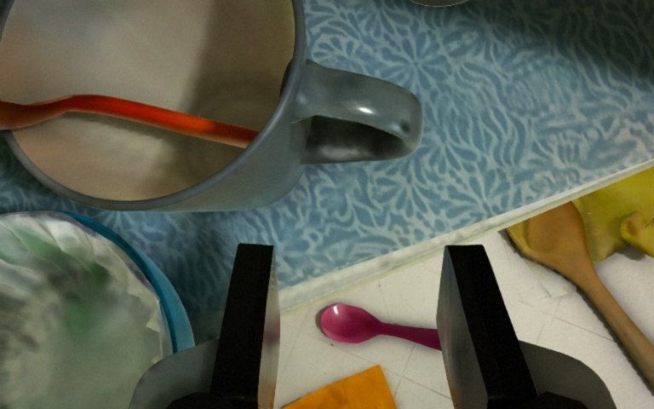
Input: fingertips to the orange spoon at column 25, row 115 under 5.5 centimetres? (Y/N)
Output: N
Input: fingertips to pixel column 22, row 205, forward component along the tool axis only in centimeters? Round it. Spell it out.
Output: fifteen centimetres
Input: What's nearer the fingertips, pixel column 171, row 337 or pixel column 198, row 4?
Output: pixel column 171, row 337
Input: Where's pixel column 22, row 205 relative to the claw, left or right?
Output: left
